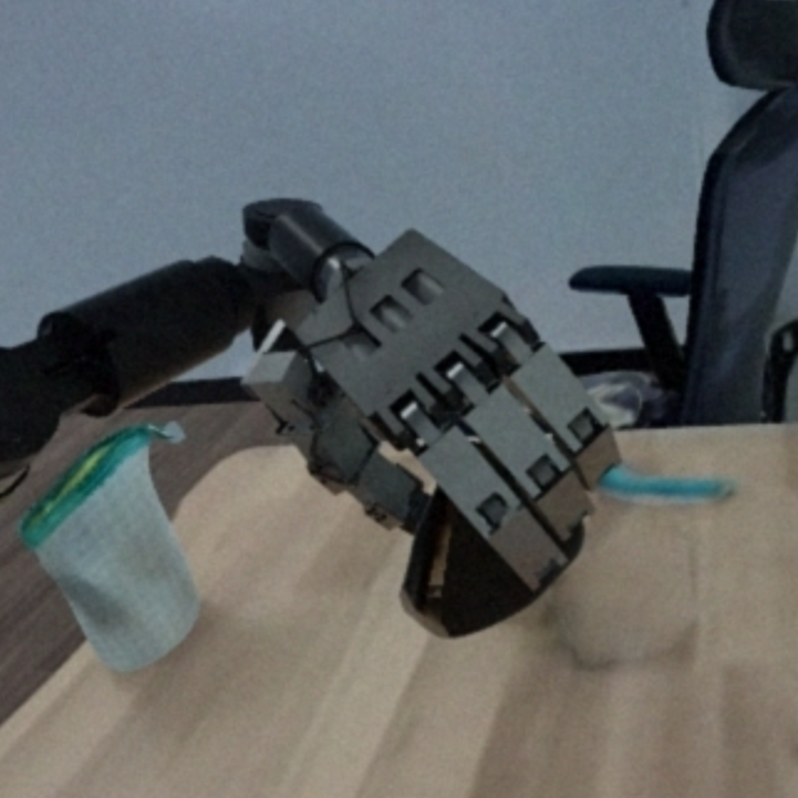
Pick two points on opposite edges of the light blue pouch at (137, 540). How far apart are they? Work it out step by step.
True size ~ 18.3 cm
Opposite edges: (82, 453), (192, 626)
Size in the image = sqrt((192 - 82)**2 + (626 - 453)**2) = 205 px
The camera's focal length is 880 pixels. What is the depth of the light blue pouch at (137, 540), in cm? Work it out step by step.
Depth = focal length * true size / size in the image = 880 * 18.3 / 205 = 78.6 cm
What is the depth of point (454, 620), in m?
0.527
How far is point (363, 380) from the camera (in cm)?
48.8
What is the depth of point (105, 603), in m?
0.721
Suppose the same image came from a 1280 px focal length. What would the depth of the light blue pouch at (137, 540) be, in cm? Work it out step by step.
Depth = focal length * true size / size in the image = 1280 * 18.3 / 205 = 114.3 cm
